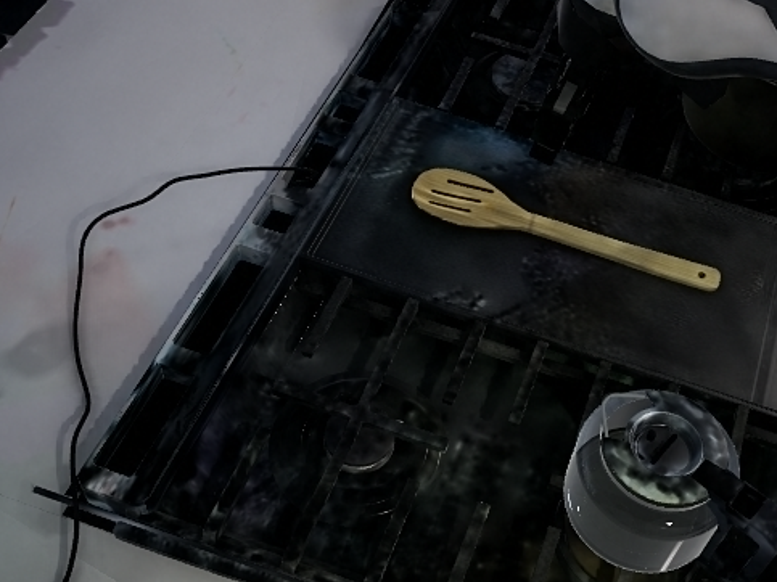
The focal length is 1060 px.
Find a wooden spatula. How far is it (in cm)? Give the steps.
Position in the image: (439, 193)
Edge pixels: (415, 183), (719, 284)
Apparent span = √((719 − 415)² + (284 − 183)²) = 320 px
Physical span ≈ 29.9 cm
Distance = focal length × physical span ÷ apparent span = 1060 × 29.9 ÷ 320 = 99.0 cm
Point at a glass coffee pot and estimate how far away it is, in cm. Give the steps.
Position in the image: (673, 515)
Edge pixels: (580, 432), (768, 562)
Apparent span = √((768 − 580)² + (562 − 432)²) = 229 px
Physical span ≈ 15.7 cm
Distance = focal length × physical span ÷ apparent span = 1060 × 15.7 ÷ 229 = 72.7 cm
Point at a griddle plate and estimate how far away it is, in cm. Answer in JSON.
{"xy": [599, 317], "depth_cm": 93.8}
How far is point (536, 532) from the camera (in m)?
0.853
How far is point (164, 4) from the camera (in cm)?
117.0
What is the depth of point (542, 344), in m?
0.905
